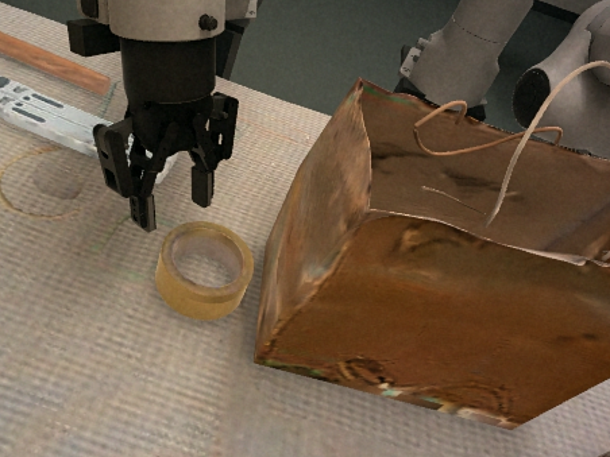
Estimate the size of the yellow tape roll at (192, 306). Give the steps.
Actual size ≈ 10.7 cm
Edges: (182, 314), (222, 226)
Size in pixels = √((222 - 182)² + (314 - 226)²) = 97 px
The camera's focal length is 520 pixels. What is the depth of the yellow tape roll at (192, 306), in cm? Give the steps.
Distance from the camera = focal length · actual size / size in pixels = 520 · 10.7 / 97 = 57.4 cm
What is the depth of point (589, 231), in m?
0.528
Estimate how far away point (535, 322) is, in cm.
42.9
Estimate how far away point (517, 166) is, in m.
0.496
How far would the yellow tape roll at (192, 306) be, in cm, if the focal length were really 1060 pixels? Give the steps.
Distance from the camera = focal length · actual size / size in pixels = 1060 · 10.7 / 97 = 116.9 cm
